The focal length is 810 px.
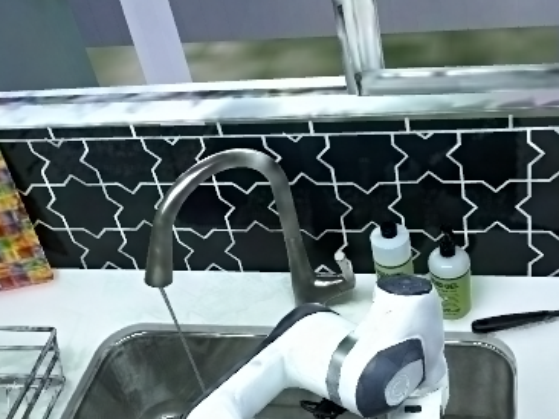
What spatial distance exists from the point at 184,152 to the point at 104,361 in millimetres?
406

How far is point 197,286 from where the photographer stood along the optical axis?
5.046ft

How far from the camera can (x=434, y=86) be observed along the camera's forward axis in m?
1.255

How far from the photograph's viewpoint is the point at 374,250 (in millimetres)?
1279

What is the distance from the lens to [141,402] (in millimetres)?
1582

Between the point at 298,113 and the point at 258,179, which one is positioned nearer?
the point at 298,113

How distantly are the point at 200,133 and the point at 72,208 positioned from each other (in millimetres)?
337

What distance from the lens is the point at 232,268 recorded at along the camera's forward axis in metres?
1.546

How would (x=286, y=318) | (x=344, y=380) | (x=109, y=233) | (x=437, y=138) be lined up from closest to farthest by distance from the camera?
(x=344, y=380) → (x=286, y=318) → (x=437, y=138) → (x=109, y=233)

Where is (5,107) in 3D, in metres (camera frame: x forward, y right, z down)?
(1.513, -0.494, -0.186)

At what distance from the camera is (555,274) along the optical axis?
136.8cm

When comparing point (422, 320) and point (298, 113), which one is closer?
point (422, 320)

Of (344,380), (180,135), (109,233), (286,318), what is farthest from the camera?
(109,233)

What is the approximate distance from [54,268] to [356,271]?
0.617m

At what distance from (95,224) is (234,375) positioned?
71.1 cm

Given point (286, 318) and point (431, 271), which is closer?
point (286, 318)

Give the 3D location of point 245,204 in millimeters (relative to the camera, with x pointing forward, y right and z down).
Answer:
(1432, -59, -10)

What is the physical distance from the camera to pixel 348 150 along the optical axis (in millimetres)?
1303

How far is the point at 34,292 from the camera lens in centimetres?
161.8

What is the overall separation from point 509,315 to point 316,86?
1.631 feet

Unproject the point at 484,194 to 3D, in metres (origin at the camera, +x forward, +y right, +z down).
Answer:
(1.295, 0.336, -0.024)

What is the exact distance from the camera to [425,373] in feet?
3.207

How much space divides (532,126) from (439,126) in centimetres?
14.2
